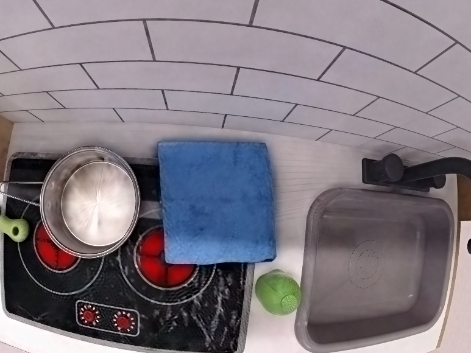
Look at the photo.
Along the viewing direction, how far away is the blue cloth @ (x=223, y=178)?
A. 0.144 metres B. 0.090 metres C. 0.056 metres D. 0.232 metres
D.
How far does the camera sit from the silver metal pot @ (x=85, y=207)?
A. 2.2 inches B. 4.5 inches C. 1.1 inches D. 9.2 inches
D.
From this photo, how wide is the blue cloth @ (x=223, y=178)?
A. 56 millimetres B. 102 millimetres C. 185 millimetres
B.
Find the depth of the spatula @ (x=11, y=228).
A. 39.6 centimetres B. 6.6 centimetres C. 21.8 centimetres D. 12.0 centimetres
C.
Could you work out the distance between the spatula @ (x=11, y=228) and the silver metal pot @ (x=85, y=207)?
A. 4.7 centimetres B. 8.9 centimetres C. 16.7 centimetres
B.
